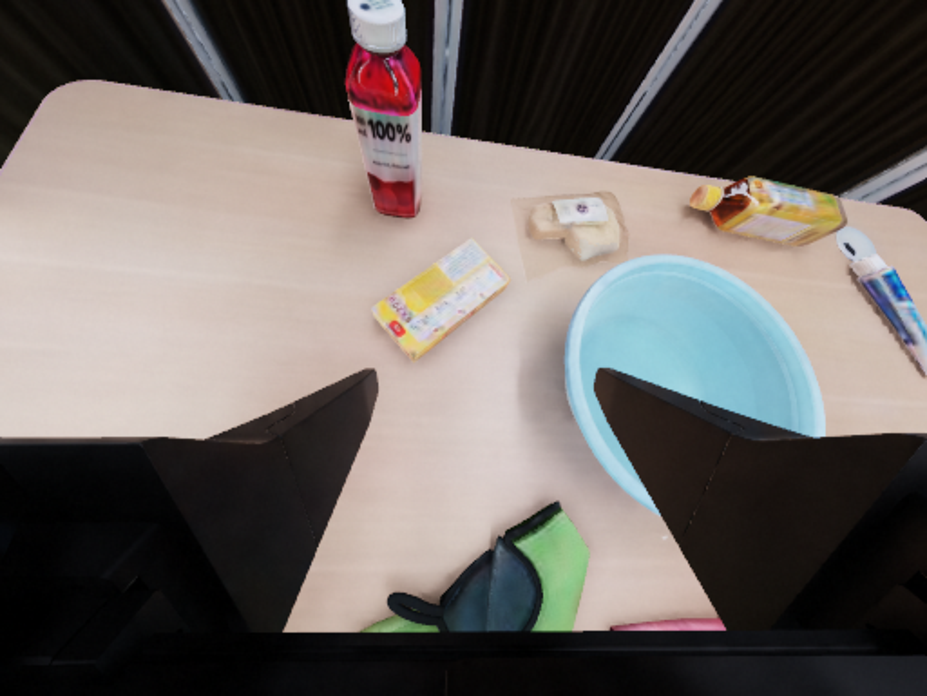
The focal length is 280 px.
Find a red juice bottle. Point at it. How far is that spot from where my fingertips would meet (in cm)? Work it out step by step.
Where the fingertips would meet: pixel (487, 381), depth ~ 11.2 cm
Red juice bottle: pixel (381, 106), depth ~ 23.7 cm
Ahead = object depth - fingertip depth = 23.7 - 11.2 = 12.5 cm
Right of the fingertips ~ -7.9 cm
Down from the fingertips ~ -21.8 cm
Total distance = sqrt(ahead**2 + right**2 + down**2) = sqrt(12.5**2 + (-7.9)**2 + (-21.8)**2) = 26.3 cm
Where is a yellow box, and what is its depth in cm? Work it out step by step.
Position in the image: (458, 280)
Edge pixels: (391, 336), (490, 257)
Size in the image = sqrt((490 - 391)**2 + (336 - 257)**2) = 127 px
Physical size ~ 15.2 cm
Distance from the camera = focal length * physical size / size in the image = 280 * 15.2 / 127 = 33.5 cm
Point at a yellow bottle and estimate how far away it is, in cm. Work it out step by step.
Position in the image: (784, 214)
Edge pixels: (719, 199), (844, 226)
Size in the image = sqrt((844 - 719)**2 + (226 - 199)**2) = 128 px
Physical size ~ 18.1 cm
Distance from the camera = focal length * physical size / size in the image = 280 * 18.1 / 128 = 39.6 cm
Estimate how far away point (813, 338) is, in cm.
40.9
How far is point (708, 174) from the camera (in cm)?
81.2
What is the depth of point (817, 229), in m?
0.408
